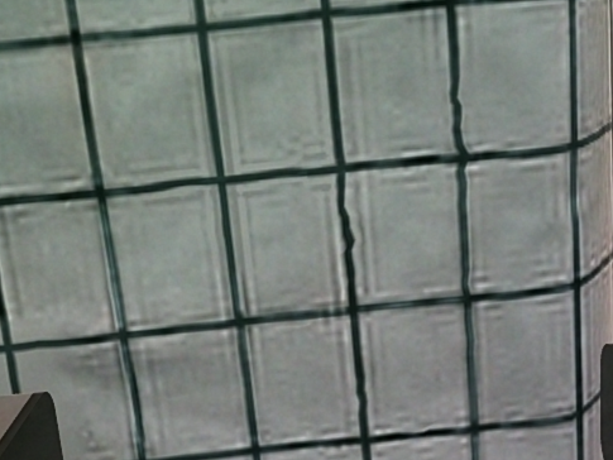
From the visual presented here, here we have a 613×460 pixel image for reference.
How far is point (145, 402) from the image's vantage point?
315 millimetres

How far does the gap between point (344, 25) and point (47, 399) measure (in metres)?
0.177

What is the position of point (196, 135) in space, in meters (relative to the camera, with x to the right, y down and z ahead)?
(-0.035, -0.030, 0.293)

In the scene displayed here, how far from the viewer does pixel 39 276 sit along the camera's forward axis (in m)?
0.304

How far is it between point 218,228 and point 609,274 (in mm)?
142

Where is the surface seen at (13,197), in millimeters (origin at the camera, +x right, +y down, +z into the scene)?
(-93, -10, 297)

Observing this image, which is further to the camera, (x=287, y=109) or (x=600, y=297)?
(x=600, y=297)

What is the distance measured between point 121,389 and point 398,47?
146mm

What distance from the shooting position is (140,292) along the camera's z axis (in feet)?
1.001

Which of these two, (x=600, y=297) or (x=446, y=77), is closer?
(x=446, y=77)

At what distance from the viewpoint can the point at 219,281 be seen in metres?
0.304

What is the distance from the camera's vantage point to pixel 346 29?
0.935 feet

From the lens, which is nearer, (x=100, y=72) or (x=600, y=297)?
(x=100, y=72)

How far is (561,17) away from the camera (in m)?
0.284

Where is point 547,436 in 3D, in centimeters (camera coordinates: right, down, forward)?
(8.5, 7.2, 31.8)

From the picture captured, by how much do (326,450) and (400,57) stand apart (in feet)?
0.447

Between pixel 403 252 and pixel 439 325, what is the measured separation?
0.094ft

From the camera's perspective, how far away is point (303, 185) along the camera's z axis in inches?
11.68

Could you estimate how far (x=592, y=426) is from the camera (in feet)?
1.063

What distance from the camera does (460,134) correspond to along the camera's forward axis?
29.3 centimetres

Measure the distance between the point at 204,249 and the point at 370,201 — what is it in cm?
5.6
